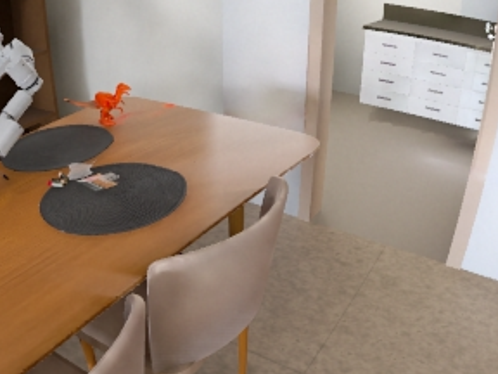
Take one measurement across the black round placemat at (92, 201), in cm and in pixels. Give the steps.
Actual size ~ 39.0 cm
Edge pixels: (40, 210), (186, 186)
Apparent size = sqrt((186 - 40)**2 + (210 - 186)**2) = 148 px
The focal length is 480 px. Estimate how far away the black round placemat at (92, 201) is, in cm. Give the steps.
Depth = focal length * actual size / apparent size = 480 * 39.0 / 148 = 126.5 cm
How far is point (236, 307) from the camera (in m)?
1.154
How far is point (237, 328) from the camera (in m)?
1.229
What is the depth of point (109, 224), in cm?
110.8
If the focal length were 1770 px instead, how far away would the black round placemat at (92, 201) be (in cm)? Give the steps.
Depth = focal length * actual size / apparent size = 1770 * 39.0 / 148 = 466.4 cm
